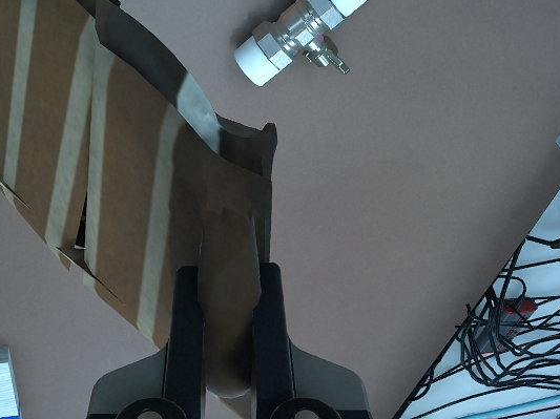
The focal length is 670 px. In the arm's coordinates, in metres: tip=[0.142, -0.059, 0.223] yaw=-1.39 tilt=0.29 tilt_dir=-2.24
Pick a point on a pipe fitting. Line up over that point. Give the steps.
Pipe fitting: at (299, 27)
Where the gripper would land: above the image
Offset right in the image ≈ 0.106 m
Offset up in the image ≈ -0.121 m
Image right, in the arm's axes = (cos(yaw), sin(yaw)) = (cos(-1.39), sin(-1.39)) = (0.180, -0.984)
Image up, in the arm's axes = (-sin(yaw), cos(yaw)) = (0.984, 0.180)
Move = offset right · image right + offset up · image up = 0.106 · (0.180, -0.984) + (-0.121) · (0.984, 0.180) = (-0.100, -0.126) m
New position = tip + move = (0.142, -0.059) + (-0.100, -0.126) = (0.042, -0.185) m
Length of the move = √((-0.100)² + (-0.126)²) = 0.161 m
Lined up before the move (within 0.02 m)? 0.161 ≥ 0.02, so no
